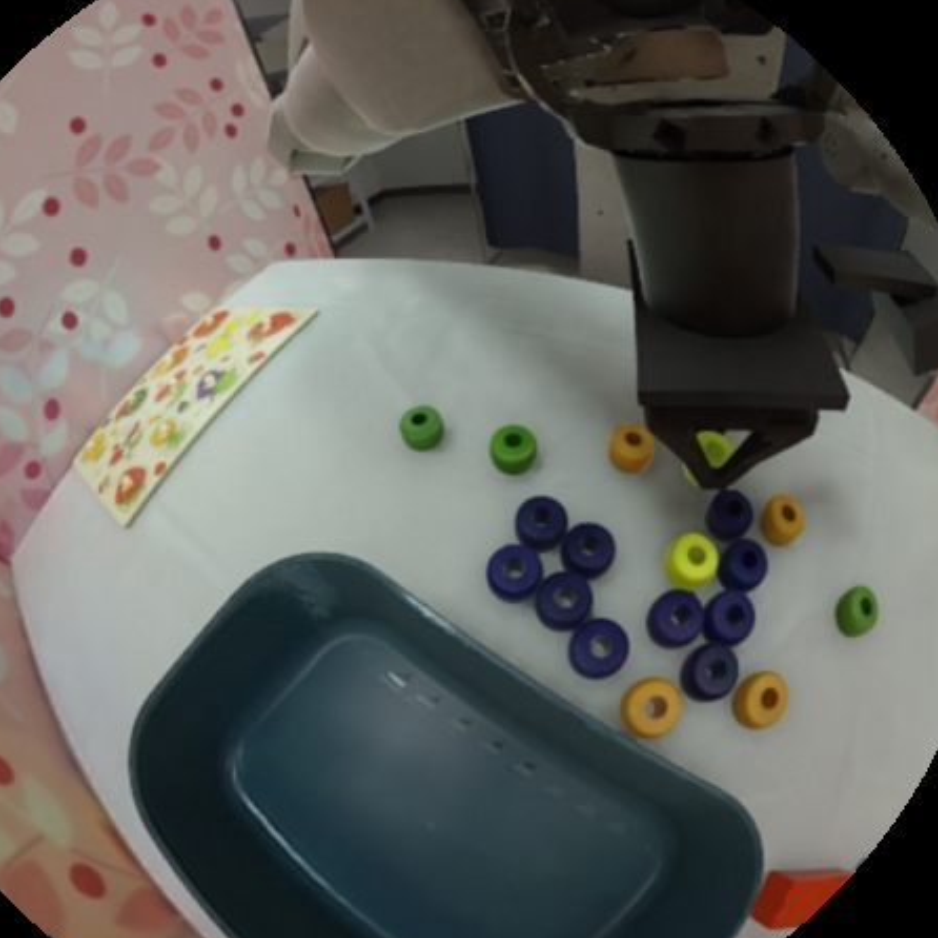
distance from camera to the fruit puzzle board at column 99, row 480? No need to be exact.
approx. 34 cm
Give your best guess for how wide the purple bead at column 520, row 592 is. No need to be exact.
approx. 3 cm
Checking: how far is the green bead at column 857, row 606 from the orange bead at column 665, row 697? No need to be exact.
approx. 13 cm
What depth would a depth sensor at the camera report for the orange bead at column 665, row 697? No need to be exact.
approx. 13 cm
